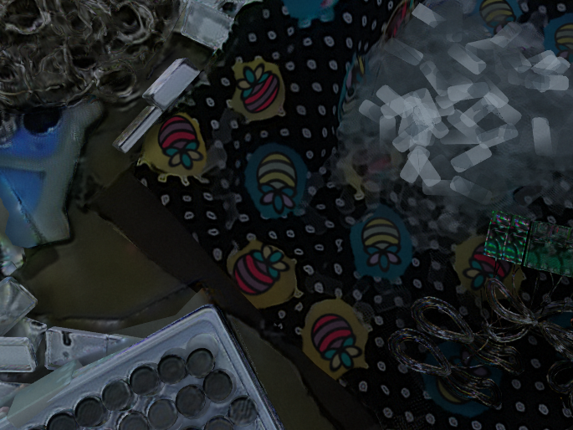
Please tell me the depth of the green circuit board strip seen at column 570, row 258 as seen from the camera. Give it in cm.
About 19.5 cm.
Along the viewing direction, how far away is the surface at column 340, row 90 in cm?
Depth: 20.9 cm.
In this picture, how far from the camera is the surface at column 175, row 196 in cm?
20.9 cm or so.
Determine whether the surface at column 558, row 323 or the surface at column 502, row 20 is closer to the camera.
The surface at column 558, row 323, by the look of it.
How far away from the viewer does the surface at column 373, row 158 sit in cm?
Around 21.8 cm.
Distance, the surface at column 5, row 180 to the green circuit board strip seen at column 570, row 258 in cm?
The distance is about 26.7 cm.
The surface at column 502, row 20 to the surface at column 340, row 90, how far in cm?
Close to 10.4 cm.
